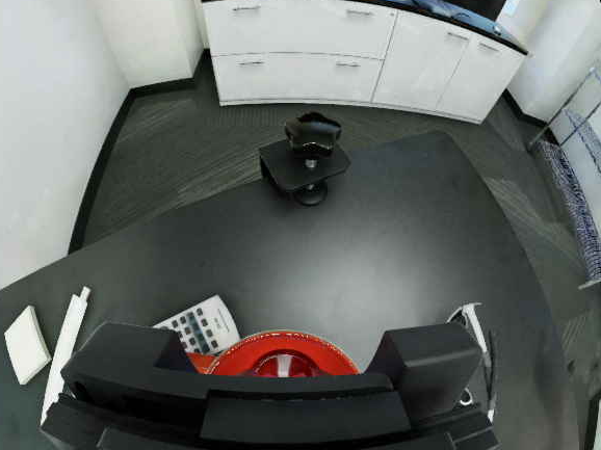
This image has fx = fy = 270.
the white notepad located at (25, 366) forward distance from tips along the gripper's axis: 0.7 inches
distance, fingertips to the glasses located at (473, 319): 6.5 inches
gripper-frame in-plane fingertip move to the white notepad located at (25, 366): left by 12.7 inches / down by 3.7 inches
